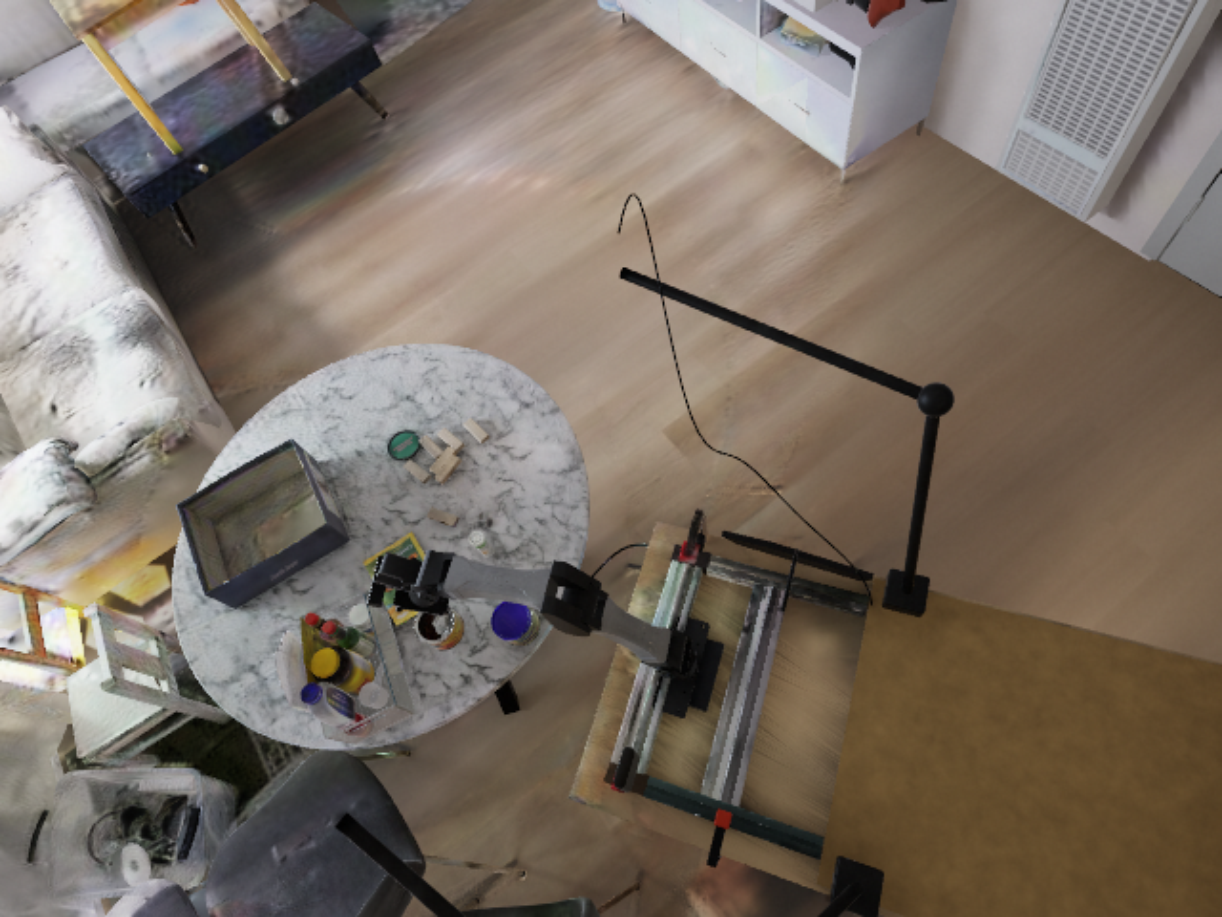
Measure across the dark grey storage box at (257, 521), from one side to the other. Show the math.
True span ≈ 29.6 cm
Opposite edges: (229, 474), (289, 576)
Span in pixels = sqrt((289 - 229)^2 + (576 - 474)^2) = 118 px
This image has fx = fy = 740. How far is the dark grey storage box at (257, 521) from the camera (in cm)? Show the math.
Depth = focal length * true span / span in pixels = 740 * 29.6 / 118 = 185.6 cm
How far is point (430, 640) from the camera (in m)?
1.471
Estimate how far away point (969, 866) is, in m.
1.316
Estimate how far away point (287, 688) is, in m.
1.395
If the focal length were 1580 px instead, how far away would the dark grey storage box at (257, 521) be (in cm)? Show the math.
Depth = focal length * true span / span in pixels = 1580 * 29.6 / 118 = 396.3 cm
